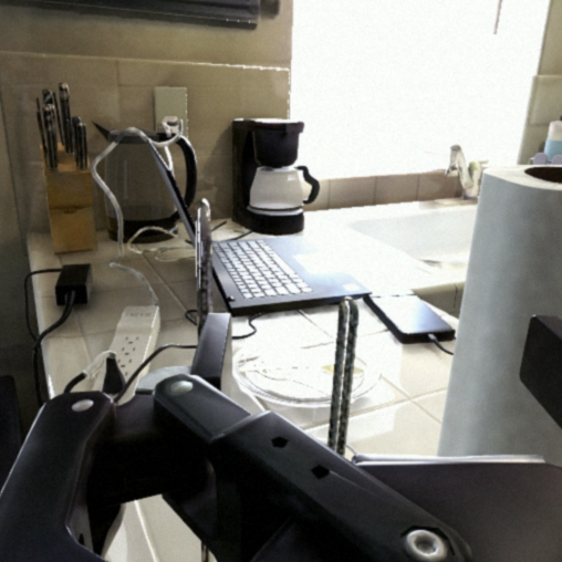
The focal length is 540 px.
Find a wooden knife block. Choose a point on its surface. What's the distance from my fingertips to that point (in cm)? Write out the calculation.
Where the fingertips would meet: at (370, 326), depth ≈ 16.7 cm
Wooden knife block: at (82, 232), depth ≈ 107.4 cm
Ahead = object depth - fingertip depth = 107.4 - 16.7 = 90.7 cm
Right of the fingertips ≈ -40.2 cm
Down from the fingertips ≈ -11.4 cm
Total distance = √(ahead² + right² + down²) = √(90.7² + (-40.2)² + (-11.4)²) = 99.9 cm
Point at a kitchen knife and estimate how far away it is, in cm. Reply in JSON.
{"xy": [47, 114], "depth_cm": 88.0}
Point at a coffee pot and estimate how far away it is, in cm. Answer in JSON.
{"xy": [284, 196], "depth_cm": 118.6}
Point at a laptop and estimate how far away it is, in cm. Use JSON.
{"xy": [266, 285], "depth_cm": 84.7}
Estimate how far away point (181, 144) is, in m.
1.097
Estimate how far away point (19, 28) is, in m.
1.069
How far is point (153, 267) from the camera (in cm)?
100.7
